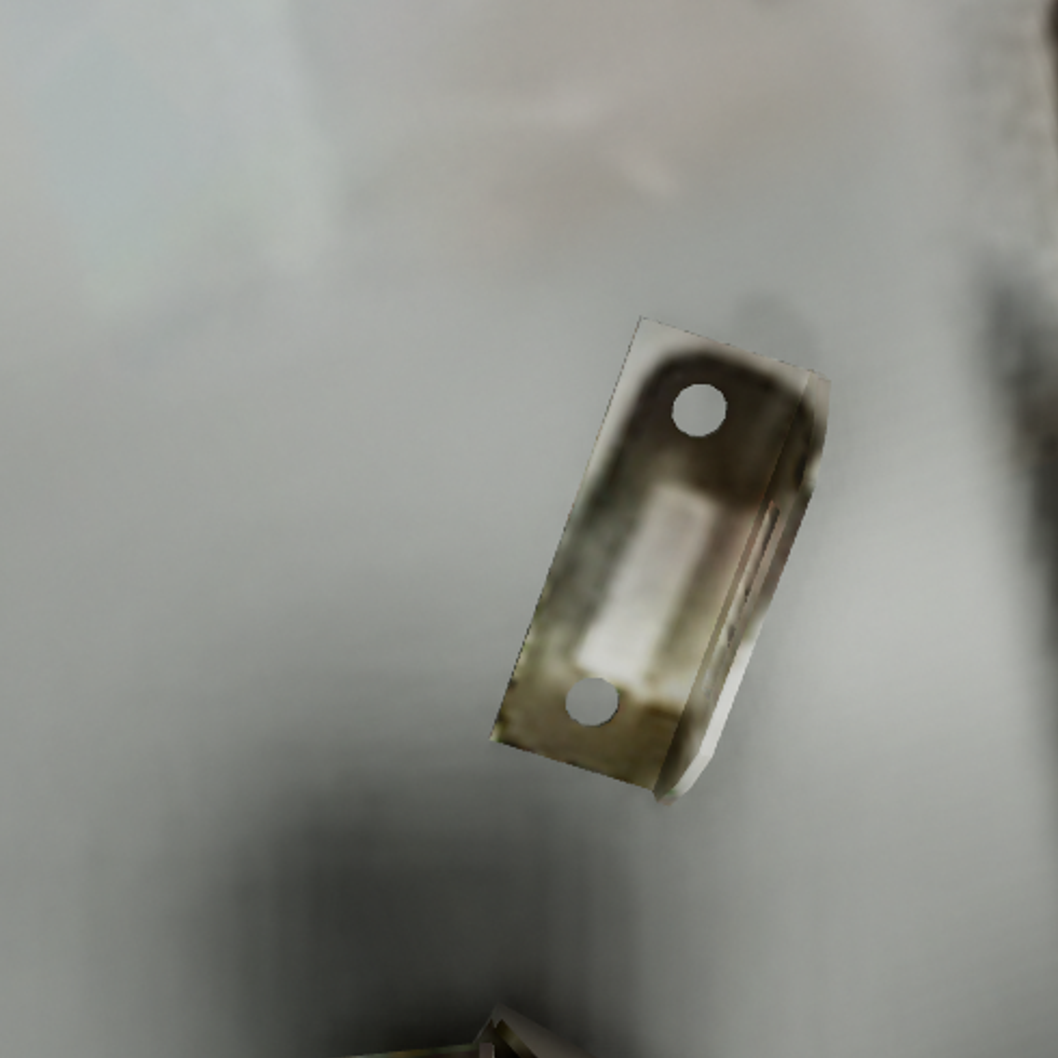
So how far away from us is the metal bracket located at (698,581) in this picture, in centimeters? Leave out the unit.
23
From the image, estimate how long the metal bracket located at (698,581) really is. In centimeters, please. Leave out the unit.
4
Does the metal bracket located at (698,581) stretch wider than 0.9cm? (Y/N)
Y
